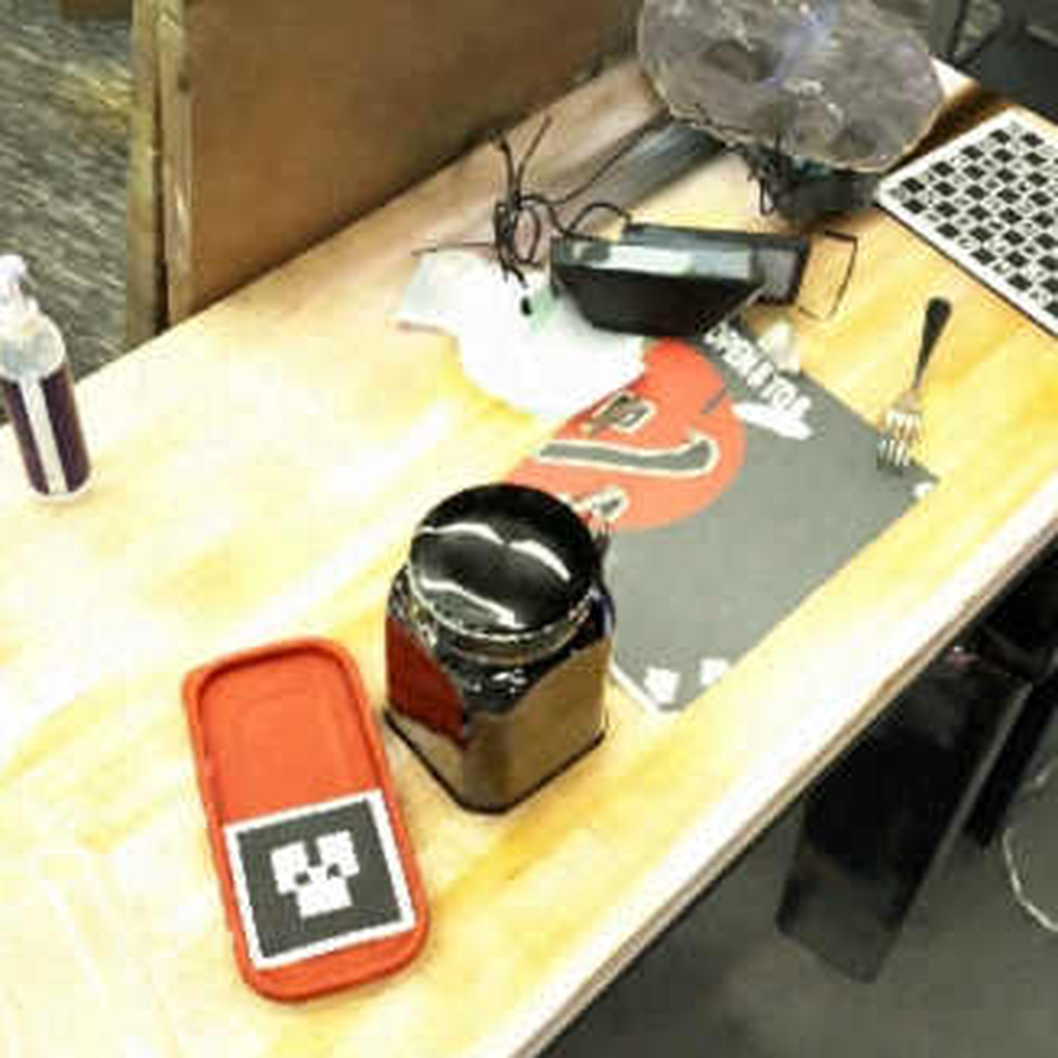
**Question:** Say the depth of the red lid.
**Answer:** 100.0 cm.

**Question:** Say the depth of the dark jar.
**Answer:** 95.0 cm.

**Question:** how wide the dark jar is?
**Answer:** 13.7 cm.

**Question:** Give me the longest visible dimension of the dark jar.
**Answer:** 21.2 cm.

